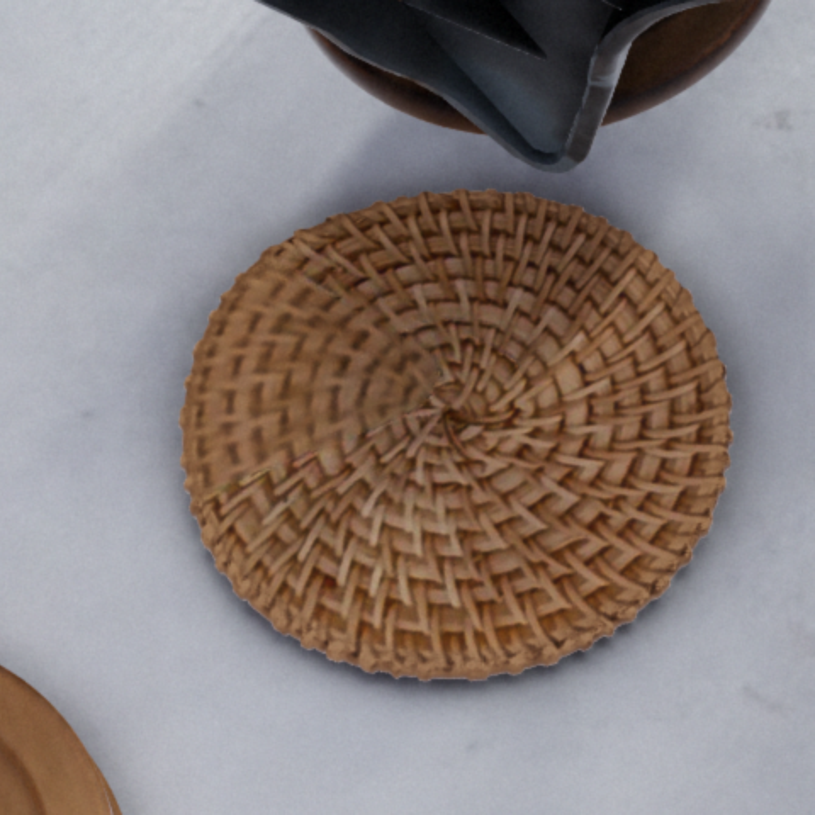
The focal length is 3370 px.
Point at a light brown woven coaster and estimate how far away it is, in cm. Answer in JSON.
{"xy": [569, 469], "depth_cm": 61.2}
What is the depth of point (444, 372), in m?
0.624
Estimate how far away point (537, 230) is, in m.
0.635
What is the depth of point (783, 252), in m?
0.634
